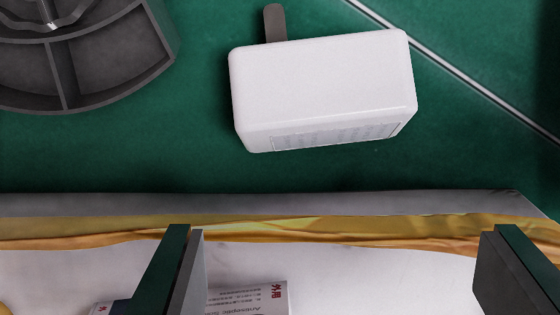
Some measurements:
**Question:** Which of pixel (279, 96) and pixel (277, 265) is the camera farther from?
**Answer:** It would be pixel (277, 265).

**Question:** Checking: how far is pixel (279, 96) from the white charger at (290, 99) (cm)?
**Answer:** They're about 0.3 centimeters apart.

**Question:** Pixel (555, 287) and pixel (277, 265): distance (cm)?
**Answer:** About 13.0 centimeters apart.

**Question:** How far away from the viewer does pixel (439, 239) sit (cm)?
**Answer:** Looks like 14.7 centimeters.

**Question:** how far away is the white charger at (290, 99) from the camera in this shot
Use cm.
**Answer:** Roughly 14.2 centimeters from the viewpoint.

